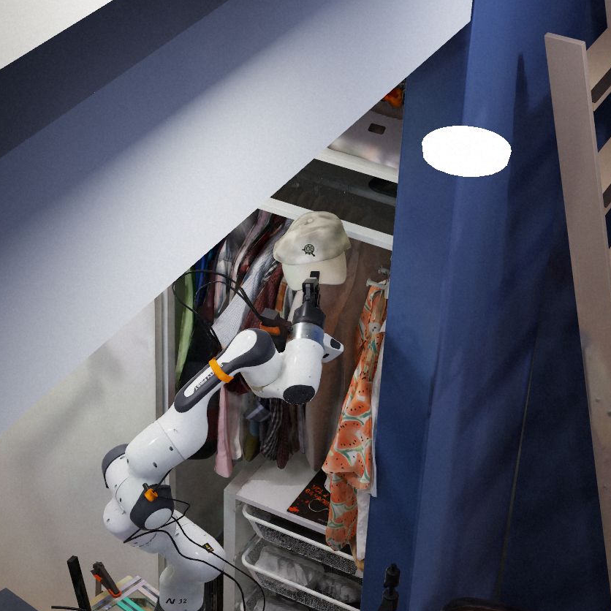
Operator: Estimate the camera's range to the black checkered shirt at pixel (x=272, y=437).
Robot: 15.2ft
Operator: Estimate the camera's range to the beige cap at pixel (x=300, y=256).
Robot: 12.9ft
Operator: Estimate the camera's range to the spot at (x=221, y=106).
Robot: 8.3ft
